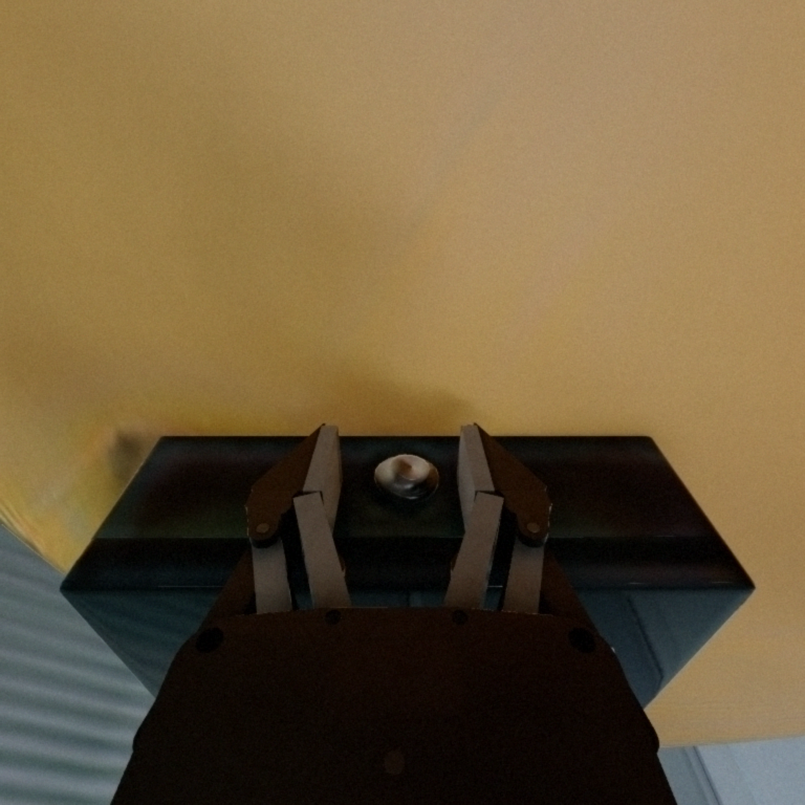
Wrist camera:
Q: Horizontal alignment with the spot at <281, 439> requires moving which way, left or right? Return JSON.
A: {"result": "left"}
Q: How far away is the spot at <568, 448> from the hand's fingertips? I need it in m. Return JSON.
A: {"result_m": 0.09}
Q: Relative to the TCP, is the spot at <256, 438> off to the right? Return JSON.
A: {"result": false}
